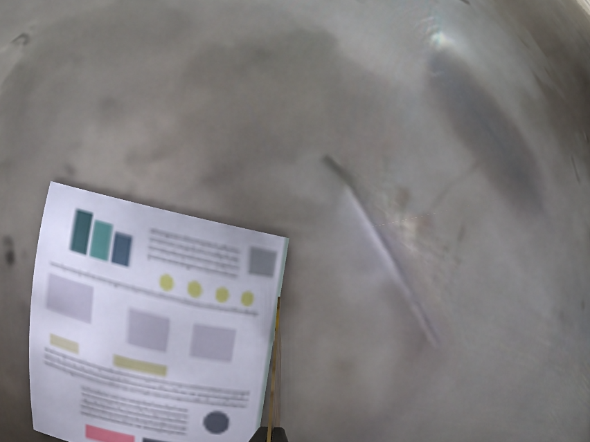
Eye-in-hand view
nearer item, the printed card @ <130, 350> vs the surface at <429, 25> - the printed card @ <130, 350>
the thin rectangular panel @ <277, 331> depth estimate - 12.9 centimetres
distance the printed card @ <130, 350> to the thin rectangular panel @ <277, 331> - 8.3 centimetres
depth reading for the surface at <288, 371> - 16.9 centimetres
